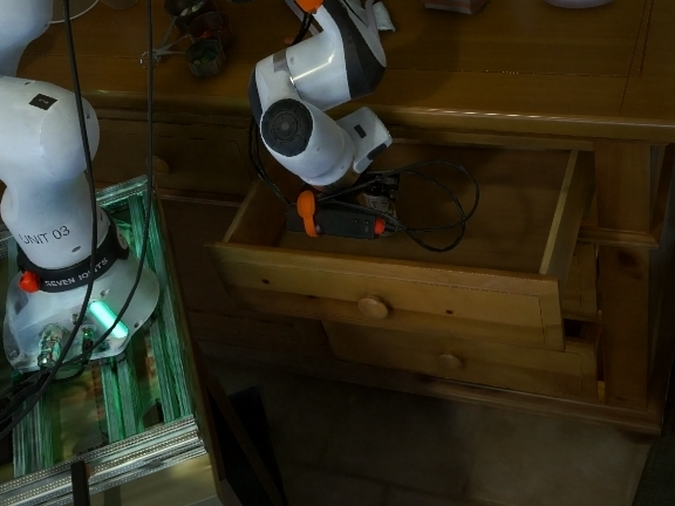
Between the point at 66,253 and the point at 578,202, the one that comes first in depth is the point at 66,253.
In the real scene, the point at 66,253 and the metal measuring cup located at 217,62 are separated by 0.5m, point to point.
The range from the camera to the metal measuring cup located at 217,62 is 1.6m.
